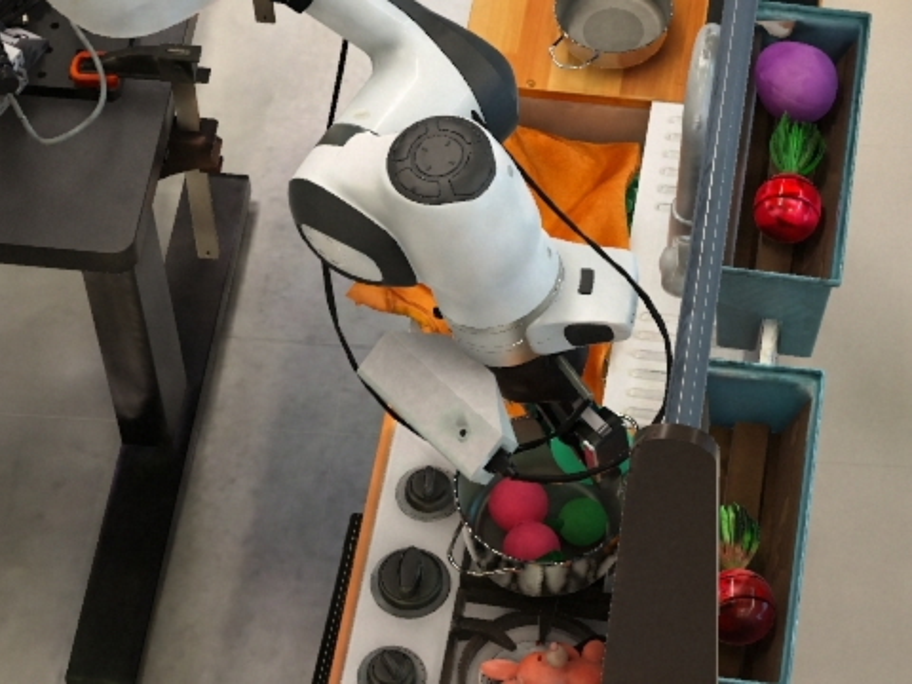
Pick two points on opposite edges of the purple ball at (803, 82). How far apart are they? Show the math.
True size ≈ 6.2 cm
Endpoints: (756, 82), (837, 82)
Apparent size = 837 - 756 = 81 px
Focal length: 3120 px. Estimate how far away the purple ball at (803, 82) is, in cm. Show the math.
Distance = focal length * true size / apparent size = 3120 * 6.2 / 81 = 238.8 cm
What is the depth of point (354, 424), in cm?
311.2
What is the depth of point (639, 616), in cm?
193.8
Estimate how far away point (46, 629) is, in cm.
300.0
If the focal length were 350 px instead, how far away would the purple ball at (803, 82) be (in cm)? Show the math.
Distance = focal length * true size / apparent size = 350 * 6.2 / 81 = 26.8 cm
